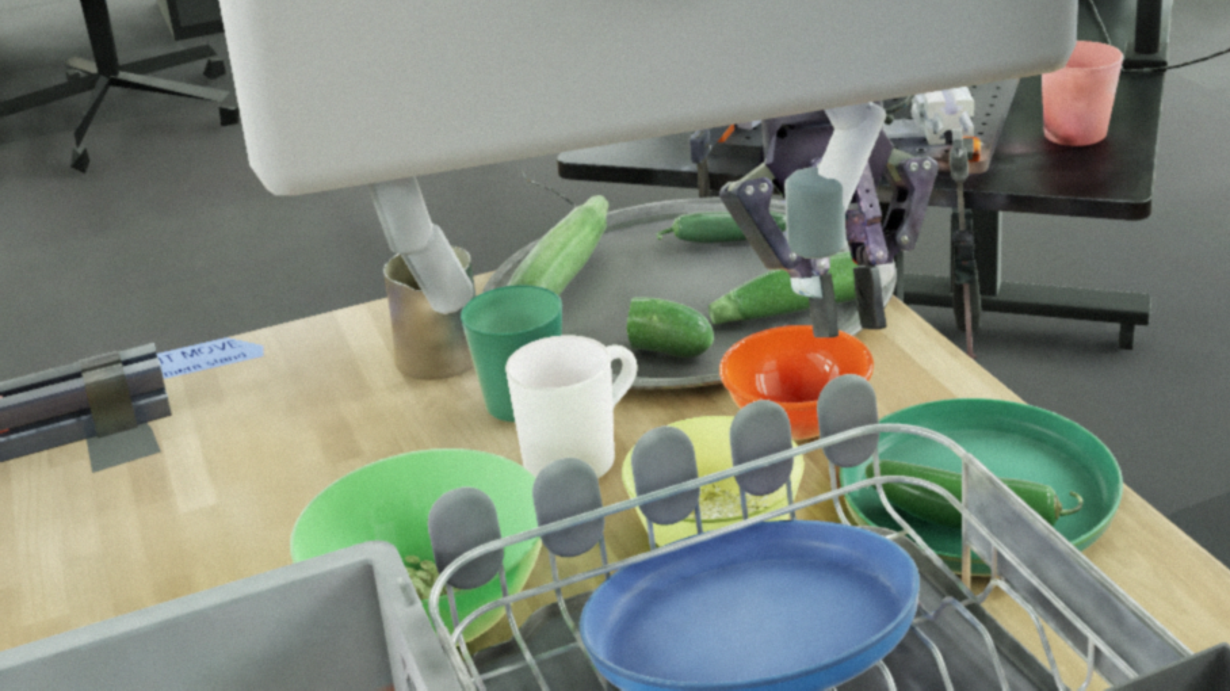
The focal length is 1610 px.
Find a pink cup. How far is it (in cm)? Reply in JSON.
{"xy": [1065, 95], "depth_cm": 157.8}
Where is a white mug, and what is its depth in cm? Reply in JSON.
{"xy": [583, 392], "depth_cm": 109.8}
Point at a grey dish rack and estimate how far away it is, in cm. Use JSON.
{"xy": [463, 558], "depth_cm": 87.4}
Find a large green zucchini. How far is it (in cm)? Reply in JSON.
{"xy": [560, 256], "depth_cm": 136.9}
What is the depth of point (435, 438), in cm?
119.8
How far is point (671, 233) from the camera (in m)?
1.481
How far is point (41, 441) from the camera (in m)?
1.212
